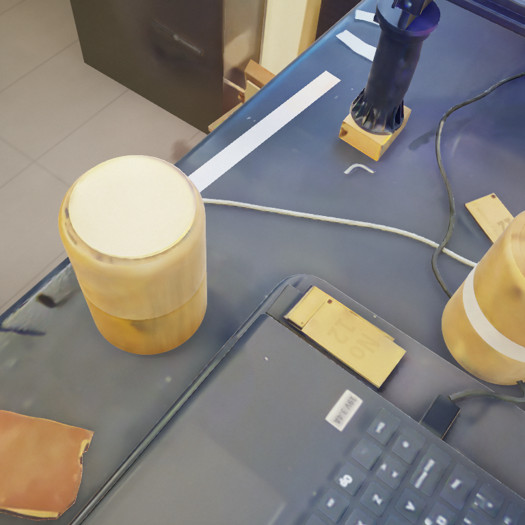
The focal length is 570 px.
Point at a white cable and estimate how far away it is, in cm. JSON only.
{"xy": [409, 234], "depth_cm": 49.2}
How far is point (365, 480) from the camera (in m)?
0.356
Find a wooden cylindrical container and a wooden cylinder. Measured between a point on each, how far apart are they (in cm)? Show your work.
Wooden cylindrical container: pixel (125, 335), depth ≈ 38.8 cm
Wooden cylinder: pixel (128, 195), depth ≈ 33.2 cm
Gap across the image ≈ 9.0 cm
Depth gap = 38.8 − 33.2 = 5.6 cm
Straight-line distance = √(gap across the image² + depth gap²) = √(9.0² + 5.6²) = 10.6 cm
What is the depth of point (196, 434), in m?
0.362
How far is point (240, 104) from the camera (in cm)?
123.1
